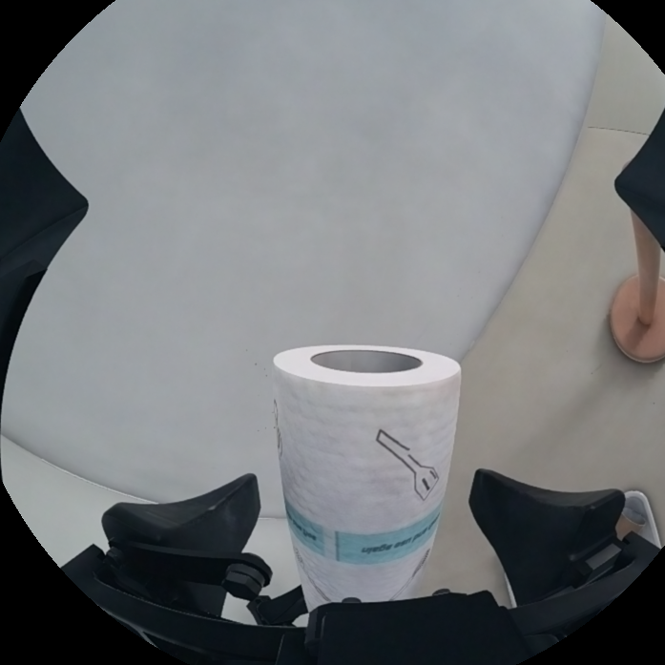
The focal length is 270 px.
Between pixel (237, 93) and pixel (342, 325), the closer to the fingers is pixel (342, 325).
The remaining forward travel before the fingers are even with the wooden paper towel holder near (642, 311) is 8.8 cm.
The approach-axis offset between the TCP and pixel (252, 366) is 28.8 cm.
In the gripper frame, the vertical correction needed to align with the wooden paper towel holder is 9.0 cm up.
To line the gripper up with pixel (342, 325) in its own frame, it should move 2.2 cm left and 8.7 cm up.
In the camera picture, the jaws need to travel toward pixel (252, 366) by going up.
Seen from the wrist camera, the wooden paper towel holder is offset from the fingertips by 35.5 cm right.
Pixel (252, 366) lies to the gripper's left.
